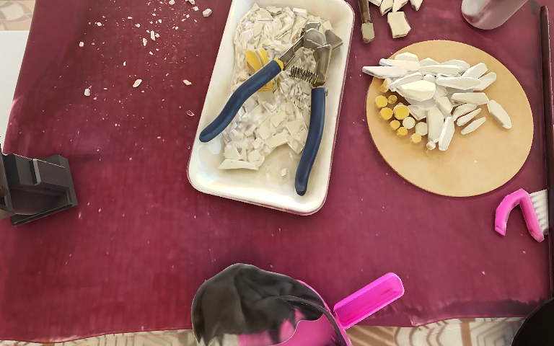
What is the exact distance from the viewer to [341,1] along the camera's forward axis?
0.347m

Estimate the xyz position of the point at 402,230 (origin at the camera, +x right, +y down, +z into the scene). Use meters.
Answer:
(0.145, 0.066, 0.312)

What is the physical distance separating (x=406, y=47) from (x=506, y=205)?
8.92 inches

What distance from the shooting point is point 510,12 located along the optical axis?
1.100 feet

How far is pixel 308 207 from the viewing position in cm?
29.7

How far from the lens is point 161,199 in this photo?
0.316 m

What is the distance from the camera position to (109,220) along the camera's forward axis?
1.022 feet

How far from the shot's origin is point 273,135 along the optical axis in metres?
0.325

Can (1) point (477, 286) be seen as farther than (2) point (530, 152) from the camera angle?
No

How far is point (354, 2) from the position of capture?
14.72 inches

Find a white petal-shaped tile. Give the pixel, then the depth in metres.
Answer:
(446,81), 0.323 metres

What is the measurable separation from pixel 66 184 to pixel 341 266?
12.55 inches

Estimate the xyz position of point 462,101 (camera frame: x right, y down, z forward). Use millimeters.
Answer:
(224, -87, 327)

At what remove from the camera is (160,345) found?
0.288 meters

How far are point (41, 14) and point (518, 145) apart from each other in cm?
63.7

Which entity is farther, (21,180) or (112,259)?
(112,259)

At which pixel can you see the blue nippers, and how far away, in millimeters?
(313, 40), 316 millimeters

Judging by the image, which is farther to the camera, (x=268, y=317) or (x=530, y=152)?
(x=530, y=152)

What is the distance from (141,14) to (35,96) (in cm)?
17.0

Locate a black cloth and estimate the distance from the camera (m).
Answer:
(244, 306), 0.237 m

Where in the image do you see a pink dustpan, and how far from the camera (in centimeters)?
(348, 307), 27.3 centimeters
